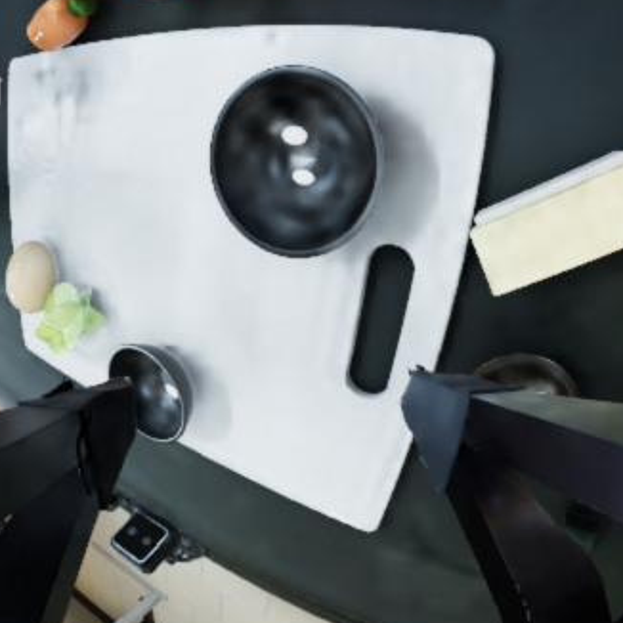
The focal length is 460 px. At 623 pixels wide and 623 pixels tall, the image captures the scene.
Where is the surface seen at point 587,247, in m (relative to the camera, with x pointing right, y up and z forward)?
(0.101, 0.021, 0.145)

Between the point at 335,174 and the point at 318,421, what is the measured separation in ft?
0.440

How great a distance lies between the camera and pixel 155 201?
0.253 meters

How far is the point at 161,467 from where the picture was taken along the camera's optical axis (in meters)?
0.351

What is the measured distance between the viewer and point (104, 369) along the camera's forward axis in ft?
1.084

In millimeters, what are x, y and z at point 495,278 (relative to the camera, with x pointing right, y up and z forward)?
(70, 12, 164)

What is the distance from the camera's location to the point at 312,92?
182 mm

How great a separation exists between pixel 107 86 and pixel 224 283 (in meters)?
0.148

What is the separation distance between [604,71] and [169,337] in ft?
0.922

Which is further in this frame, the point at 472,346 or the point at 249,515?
the point at 249,515

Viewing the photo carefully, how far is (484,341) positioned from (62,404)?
0.185 metres

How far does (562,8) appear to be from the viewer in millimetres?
141

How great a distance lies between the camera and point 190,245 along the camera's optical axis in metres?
0.252

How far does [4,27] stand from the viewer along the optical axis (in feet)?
0.910

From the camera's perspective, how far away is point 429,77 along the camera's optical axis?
6.70 inches

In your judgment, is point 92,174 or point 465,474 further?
point 92,174

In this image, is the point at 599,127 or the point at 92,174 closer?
the point at 599,127
